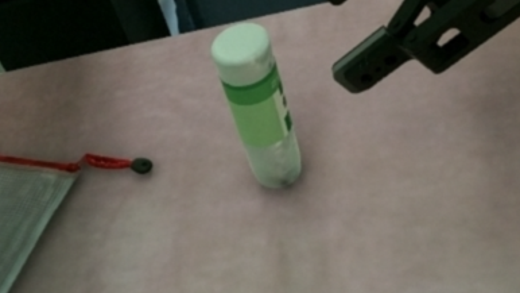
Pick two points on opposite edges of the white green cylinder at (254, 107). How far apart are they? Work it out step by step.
True size ≈ 3.4 cm
Endpoints: (233, 115), (285, 97)
Size in pixels = √((285 − 233)² + (115 − 97)²) = 55 px
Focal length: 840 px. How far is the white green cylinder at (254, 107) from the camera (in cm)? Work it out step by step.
Distance = focal length × true size ÷ size in pixels = 840 × 3.4 ÷ 55 = 51.9 cm
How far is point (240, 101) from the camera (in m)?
0.510
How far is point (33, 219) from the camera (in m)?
0.623
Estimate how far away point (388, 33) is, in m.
0.432
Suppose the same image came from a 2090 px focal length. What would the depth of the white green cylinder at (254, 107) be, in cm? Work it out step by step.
Distance = focal length × true size ÷ size in pixels = 2090 × 3.4 ÷ 55 = 129.2 cm
